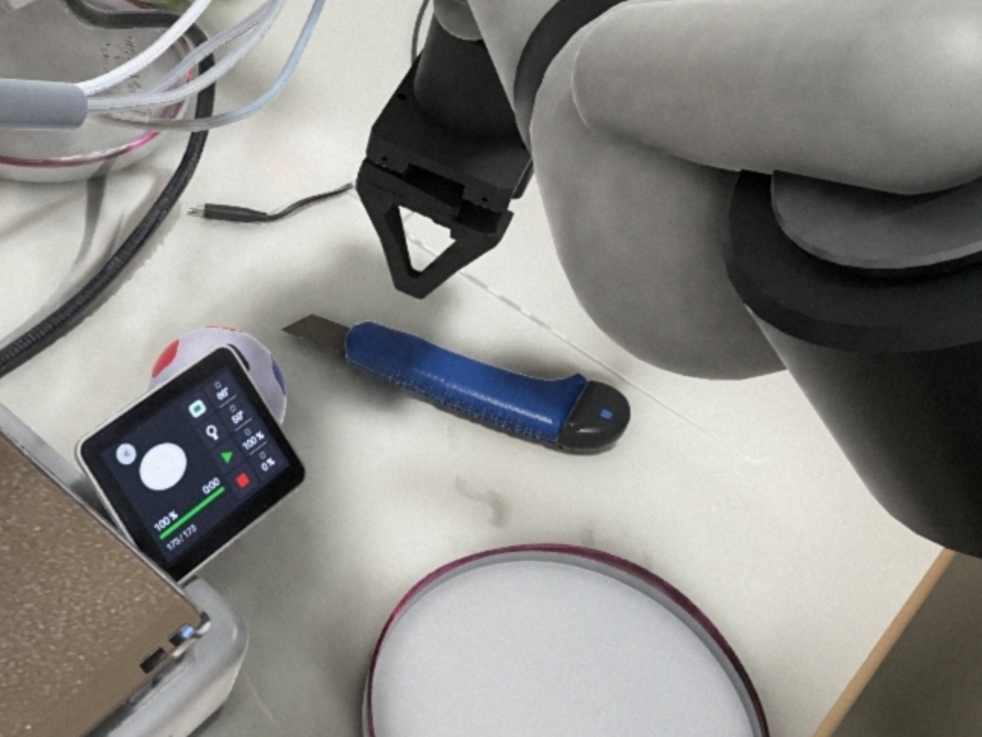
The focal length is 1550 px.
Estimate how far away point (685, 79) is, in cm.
28.7
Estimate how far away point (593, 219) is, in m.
0.317
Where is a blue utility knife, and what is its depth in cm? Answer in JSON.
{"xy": [496, 402], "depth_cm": 77.3}
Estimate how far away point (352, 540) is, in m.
0.725
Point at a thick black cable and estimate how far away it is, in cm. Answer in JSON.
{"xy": [91, 285], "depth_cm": 79.0}
